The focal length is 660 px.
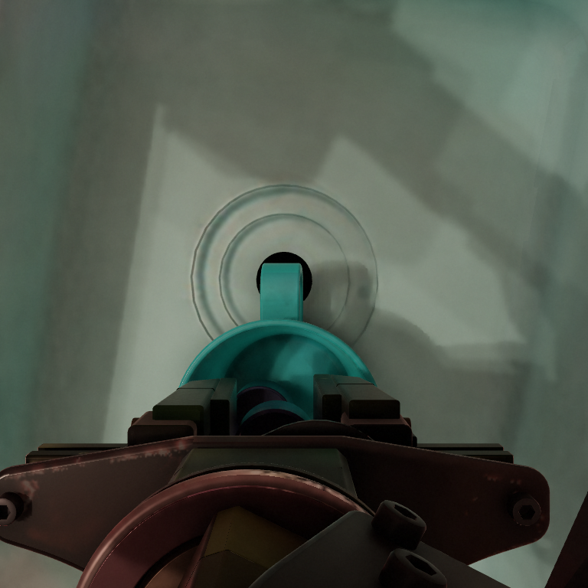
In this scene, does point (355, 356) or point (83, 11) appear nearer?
point (355, 356)

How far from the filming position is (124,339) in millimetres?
240

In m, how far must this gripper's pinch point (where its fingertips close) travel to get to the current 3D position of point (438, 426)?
0.079

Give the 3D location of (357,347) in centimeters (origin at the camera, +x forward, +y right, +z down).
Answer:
(23.8, 2.3, 1.9)

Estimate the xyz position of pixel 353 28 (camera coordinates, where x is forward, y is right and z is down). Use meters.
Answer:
(0.234, 0.021, -0.094)

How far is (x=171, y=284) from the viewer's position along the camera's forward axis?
0.239m

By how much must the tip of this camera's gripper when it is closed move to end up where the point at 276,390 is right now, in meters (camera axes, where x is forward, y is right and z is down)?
(0.037, -0.001, -0.003)

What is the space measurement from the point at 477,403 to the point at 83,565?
0.516ft

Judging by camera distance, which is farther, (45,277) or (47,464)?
(45,277)

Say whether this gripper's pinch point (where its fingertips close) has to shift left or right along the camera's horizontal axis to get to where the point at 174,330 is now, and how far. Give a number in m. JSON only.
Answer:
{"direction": "left", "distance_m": 0.038}

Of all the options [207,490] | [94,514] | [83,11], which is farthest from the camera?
[83,11]

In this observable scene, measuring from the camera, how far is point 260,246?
24.0cm

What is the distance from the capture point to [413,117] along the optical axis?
0.235 m

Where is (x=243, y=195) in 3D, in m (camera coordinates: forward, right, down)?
(0.238, -0.018, -0.035)

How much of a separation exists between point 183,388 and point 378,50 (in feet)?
0.470

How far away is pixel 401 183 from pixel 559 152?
0.055m

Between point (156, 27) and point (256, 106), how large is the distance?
4.5 cm

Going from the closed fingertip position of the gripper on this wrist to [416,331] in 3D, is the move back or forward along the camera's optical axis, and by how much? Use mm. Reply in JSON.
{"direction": "forward", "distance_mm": 54}

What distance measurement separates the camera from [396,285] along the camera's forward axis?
237 millimetres

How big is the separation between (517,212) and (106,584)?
20.0 centimetres

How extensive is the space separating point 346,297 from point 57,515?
0.463ft

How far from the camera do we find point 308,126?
0.774 ft

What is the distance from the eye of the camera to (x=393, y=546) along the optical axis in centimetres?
5.8

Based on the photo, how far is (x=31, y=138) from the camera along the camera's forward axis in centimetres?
20.5

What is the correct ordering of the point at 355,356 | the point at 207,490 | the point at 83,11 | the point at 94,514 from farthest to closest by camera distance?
the point at 83,11
the point at 355,356
the point at 94,514
the point at 207,490

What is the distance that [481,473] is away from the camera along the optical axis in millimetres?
118

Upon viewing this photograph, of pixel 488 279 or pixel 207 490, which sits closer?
pixel 207 490
